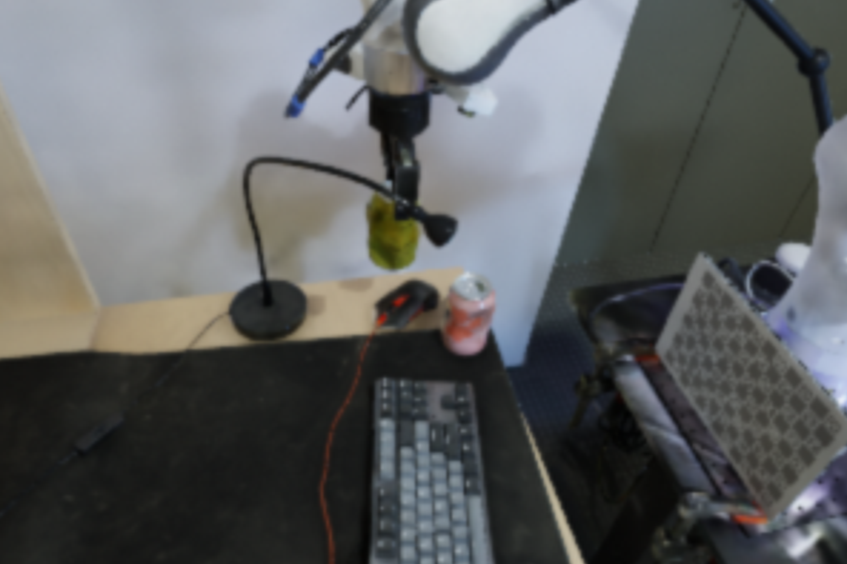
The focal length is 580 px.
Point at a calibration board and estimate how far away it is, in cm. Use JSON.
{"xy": [719, 373], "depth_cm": 75.8}
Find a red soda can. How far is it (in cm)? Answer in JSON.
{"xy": [473, 316], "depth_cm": 79.3}
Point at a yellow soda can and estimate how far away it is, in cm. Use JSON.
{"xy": [384, 230], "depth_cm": 77.1}
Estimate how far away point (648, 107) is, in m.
1.82
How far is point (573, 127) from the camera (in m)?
1.29
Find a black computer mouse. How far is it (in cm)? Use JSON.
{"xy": [387, 313], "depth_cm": 88.2}
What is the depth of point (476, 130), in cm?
123.3
